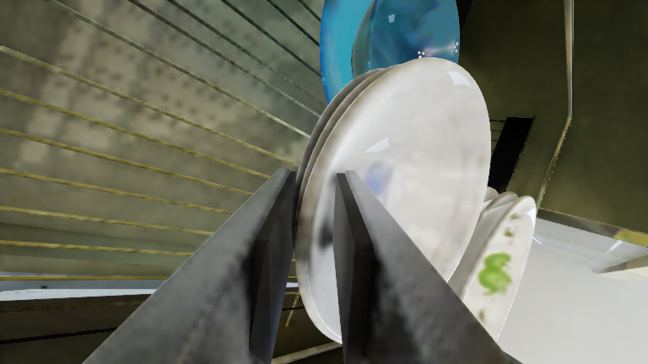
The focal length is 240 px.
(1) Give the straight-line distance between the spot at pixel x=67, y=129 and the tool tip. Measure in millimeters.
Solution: 212
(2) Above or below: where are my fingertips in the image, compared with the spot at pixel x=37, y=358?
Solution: above
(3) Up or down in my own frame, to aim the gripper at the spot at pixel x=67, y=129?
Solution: up
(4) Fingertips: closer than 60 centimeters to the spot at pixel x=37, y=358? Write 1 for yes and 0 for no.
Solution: 1
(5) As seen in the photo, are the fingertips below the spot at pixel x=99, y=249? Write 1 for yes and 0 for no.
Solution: 0
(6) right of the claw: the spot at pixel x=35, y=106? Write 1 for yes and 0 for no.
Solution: 0
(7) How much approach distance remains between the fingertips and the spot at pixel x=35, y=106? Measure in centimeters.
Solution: 9
